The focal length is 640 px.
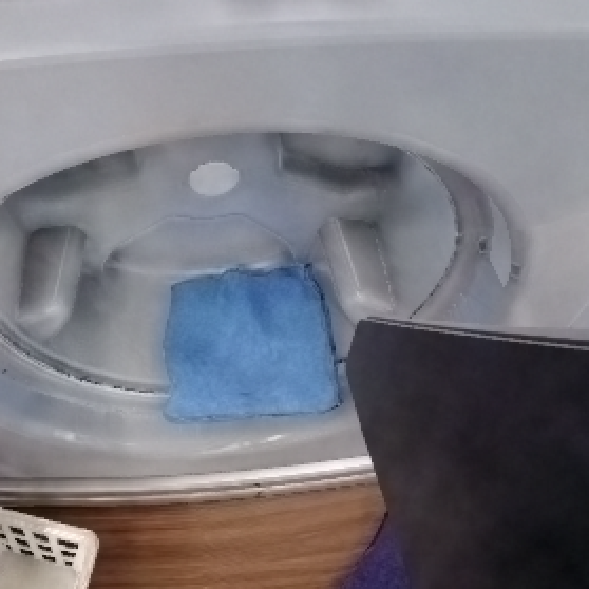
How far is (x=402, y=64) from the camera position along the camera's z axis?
0.512ft

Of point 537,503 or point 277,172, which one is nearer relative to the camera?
point 537,503

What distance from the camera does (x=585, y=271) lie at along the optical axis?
0.275 meters

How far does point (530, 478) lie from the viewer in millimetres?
55

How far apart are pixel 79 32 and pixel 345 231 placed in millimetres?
257

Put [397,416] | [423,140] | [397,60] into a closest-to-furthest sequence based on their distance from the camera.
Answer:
[397,416] → [397,60] → [423,140]

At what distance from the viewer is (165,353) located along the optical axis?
0.379m

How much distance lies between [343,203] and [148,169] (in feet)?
0.382

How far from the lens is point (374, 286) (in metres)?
0.365

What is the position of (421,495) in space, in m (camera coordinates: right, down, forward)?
(0.016, 0.025, 0.077)

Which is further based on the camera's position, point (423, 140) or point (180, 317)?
point (180, 317)

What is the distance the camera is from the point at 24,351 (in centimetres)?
32.0

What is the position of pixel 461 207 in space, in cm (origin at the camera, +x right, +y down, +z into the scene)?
(7.2, -3.4, 26.6)

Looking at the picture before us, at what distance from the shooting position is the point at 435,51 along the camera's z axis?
6.09 inches

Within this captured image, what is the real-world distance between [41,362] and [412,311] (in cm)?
20.5

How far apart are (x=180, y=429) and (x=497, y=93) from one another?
0.950ft

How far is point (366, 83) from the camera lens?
159 millimetres
